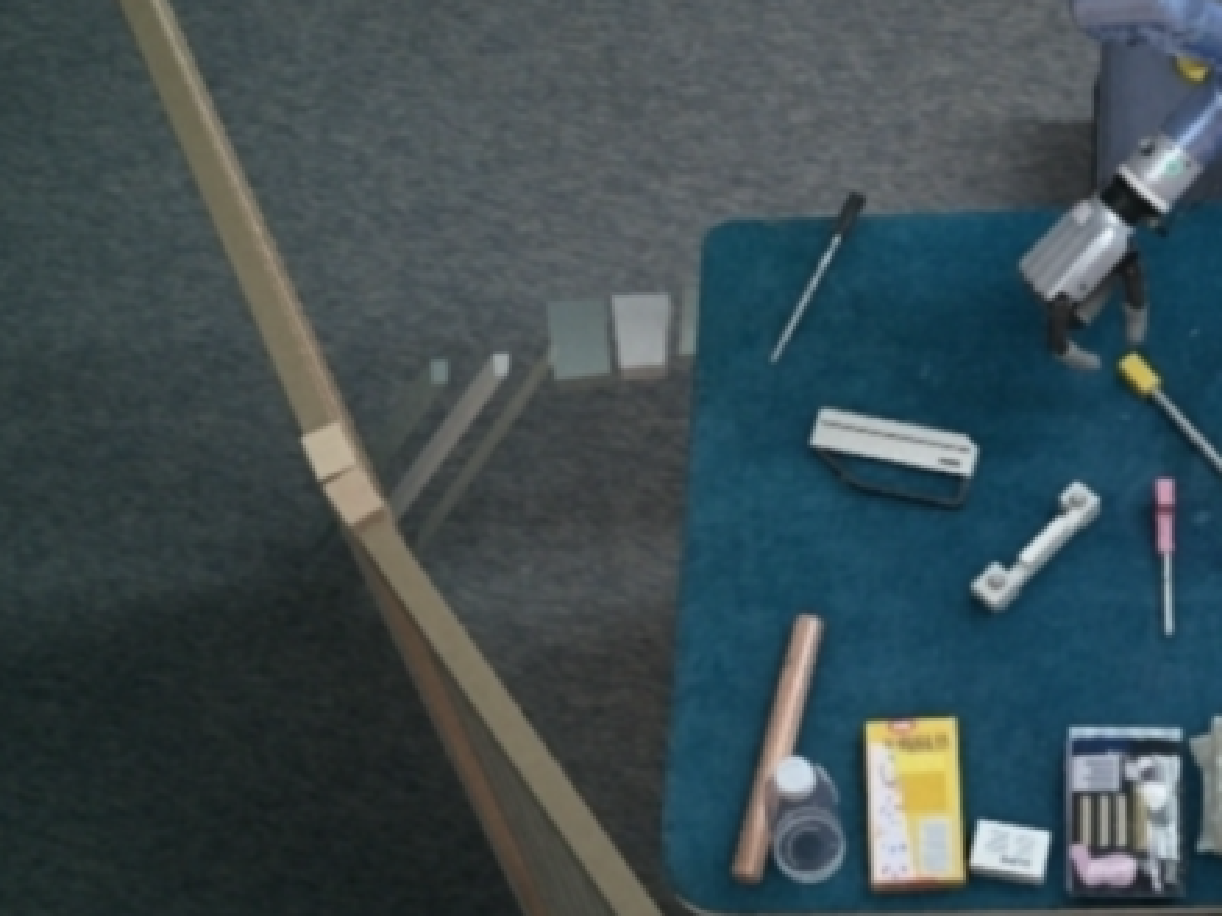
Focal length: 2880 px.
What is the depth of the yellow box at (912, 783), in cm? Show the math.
Actual span: about 15.2 cm
Edges: (909, 721), (918, 887)
Span in the image = sqrt((918 - 909)^2 + (887 - 721)^2) = 166 px
Distance from the camera = focal length * actual span / span in the image = 2880 * 15.2 / 166 = 263.7 cm
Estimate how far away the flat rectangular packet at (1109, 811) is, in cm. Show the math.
Actual span: about 10.0 cm
Edges: (1066, 811), (1182, 811)
Span in the image = 1182 - 1066 = 116 px
Distance from the camera = focal length * actual span / span in the image = 2880 * 10.0 / 116 = 248.3 cm
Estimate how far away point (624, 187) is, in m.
3.789
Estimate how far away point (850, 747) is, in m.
2.574
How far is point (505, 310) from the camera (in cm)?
369.9
